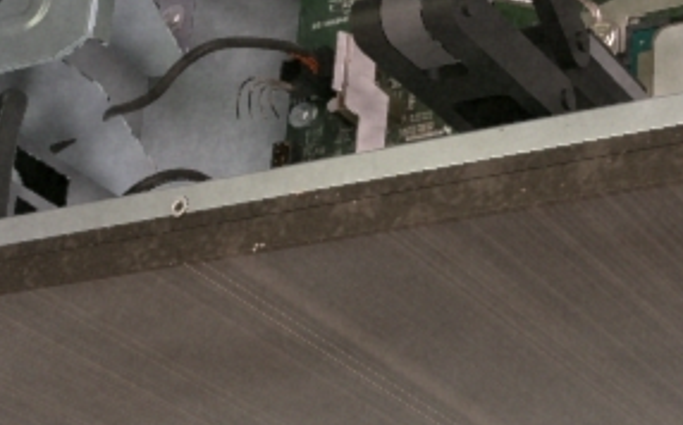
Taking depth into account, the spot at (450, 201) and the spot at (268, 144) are twenty-five centimetres apart.
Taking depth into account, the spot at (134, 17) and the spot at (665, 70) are eighteen centimetres apart.
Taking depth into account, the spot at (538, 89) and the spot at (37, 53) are eighteen centimetres apart.
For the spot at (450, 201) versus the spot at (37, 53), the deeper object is the spot at (37, 53).
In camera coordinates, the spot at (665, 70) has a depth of fifty-four centimetres.
